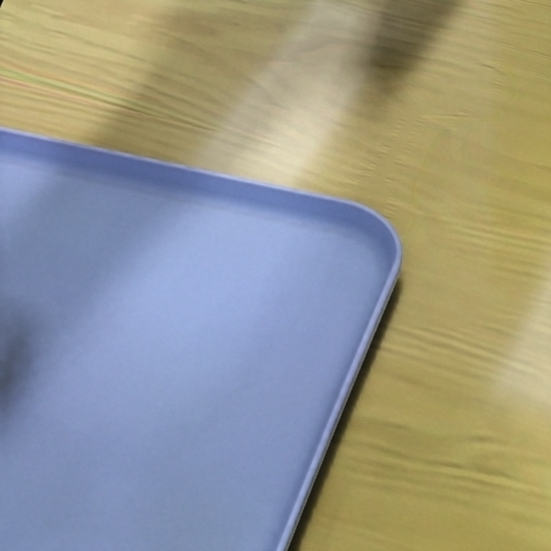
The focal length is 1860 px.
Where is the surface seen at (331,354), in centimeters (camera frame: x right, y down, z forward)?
(2.1, 3.0, 71.9)

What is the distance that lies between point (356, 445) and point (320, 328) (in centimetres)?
5.9

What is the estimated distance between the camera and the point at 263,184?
2.540 ft

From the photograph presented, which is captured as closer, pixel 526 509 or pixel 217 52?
pixel 526 509

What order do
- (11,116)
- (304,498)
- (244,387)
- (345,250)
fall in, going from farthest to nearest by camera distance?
(11,116) → (345,250) → (244,387) → (304,498)

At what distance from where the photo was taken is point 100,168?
2.606 feet

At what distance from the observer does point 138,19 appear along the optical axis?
891mm

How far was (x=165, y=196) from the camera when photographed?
78.7cm

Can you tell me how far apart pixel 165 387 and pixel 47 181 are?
0.439 ft

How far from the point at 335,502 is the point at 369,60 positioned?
0.269 meters

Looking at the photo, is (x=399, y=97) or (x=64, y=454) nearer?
(x=64, y=454)

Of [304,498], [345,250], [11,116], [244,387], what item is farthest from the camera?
[11,116]

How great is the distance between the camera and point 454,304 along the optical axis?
745mm

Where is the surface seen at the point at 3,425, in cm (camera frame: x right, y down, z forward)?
(-10.1, 5.5, 69.1)

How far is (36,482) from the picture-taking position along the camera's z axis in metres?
0.671

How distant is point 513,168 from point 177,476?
227mm

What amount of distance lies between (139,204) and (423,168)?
12.5 cm

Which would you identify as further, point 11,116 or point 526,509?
point 11,116

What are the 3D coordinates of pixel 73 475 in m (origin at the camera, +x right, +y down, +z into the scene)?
(-0.073, 0.072, 0.673)

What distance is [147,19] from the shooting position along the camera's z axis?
891 millimetres

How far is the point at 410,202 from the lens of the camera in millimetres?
791

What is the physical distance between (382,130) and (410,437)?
18.4 cm

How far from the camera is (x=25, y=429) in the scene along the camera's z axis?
0.690 meters
